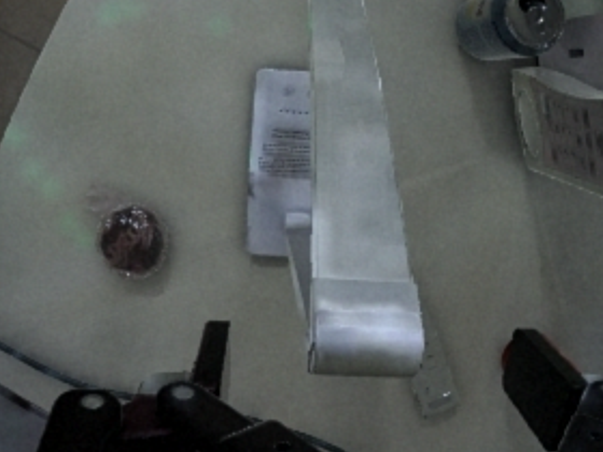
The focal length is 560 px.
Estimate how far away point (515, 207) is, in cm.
54.9
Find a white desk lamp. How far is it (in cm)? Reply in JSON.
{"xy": [339, 220], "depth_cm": 19.6}
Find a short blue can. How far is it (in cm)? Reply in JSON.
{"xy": [505, 24], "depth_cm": 39.4}
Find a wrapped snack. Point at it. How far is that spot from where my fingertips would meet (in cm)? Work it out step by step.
Where the fingertips would meet: at (368, 336), depth: about 17.2 cm
Wrapped snack: at (123, 250), depth: about 51.5 cm
Forward = object depth - fingertip depth = 51.5 - 17.2 = 34.3 cm
Right of the fingertips: about -17.8 cm
Down from the fingertips: about -1.1 cm
Straight-line distance = sqrt(forward^2 + right^2 + down^2) = sqrt(34.3^2 + (-17.8)^2 + (-1.1)^2) = 38.7 cm
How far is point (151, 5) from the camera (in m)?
0.498
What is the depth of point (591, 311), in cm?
58.0
